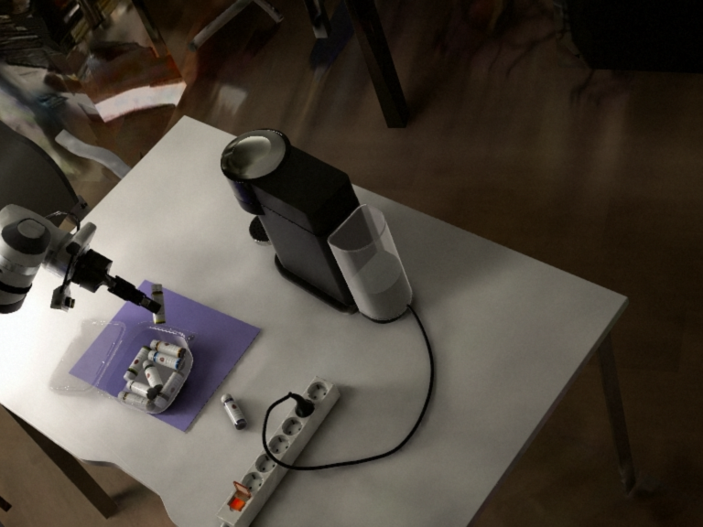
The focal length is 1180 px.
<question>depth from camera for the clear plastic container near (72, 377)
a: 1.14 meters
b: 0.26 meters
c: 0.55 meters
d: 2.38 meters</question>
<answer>d</answer>
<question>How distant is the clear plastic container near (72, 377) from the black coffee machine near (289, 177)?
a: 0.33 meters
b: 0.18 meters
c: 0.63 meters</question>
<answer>c</answer>
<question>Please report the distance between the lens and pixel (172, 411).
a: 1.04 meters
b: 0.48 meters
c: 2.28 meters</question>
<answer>c</answer>
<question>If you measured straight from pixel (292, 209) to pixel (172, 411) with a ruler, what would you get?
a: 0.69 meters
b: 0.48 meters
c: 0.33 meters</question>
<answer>b</answer>
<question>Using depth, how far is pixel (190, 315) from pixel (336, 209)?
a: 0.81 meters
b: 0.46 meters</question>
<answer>b</answer>
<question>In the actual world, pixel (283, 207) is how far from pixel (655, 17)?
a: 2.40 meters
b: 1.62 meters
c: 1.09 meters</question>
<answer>b</answer>
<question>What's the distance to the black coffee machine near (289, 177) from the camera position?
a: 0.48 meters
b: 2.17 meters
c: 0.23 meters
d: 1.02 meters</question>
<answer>b</answer>
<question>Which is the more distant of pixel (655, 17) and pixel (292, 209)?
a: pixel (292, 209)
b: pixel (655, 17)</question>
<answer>b</answer>
